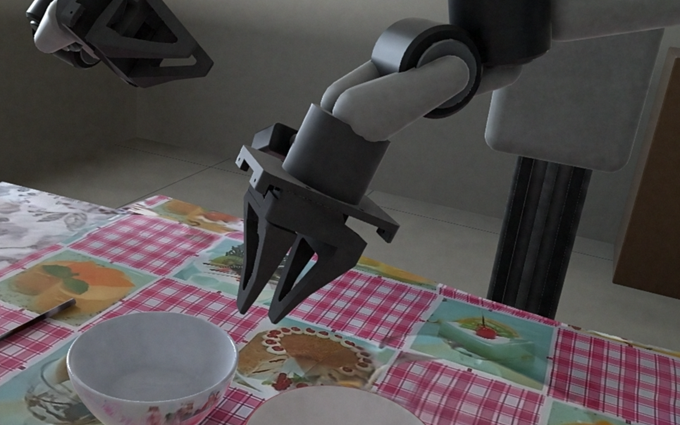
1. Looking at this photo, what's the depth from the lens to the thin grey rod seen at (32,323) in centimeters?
57.0
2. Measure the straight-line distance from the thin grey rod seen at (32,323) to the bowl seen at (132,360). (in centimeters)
12.2
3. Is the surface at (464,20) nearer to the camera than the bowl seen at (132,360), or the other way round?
surface at (464,20)
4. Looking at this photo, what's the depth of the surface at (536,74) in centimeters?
82.7
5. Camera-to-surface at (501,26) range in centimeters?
42.9
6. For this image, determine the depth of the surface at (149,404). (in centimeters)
41.5
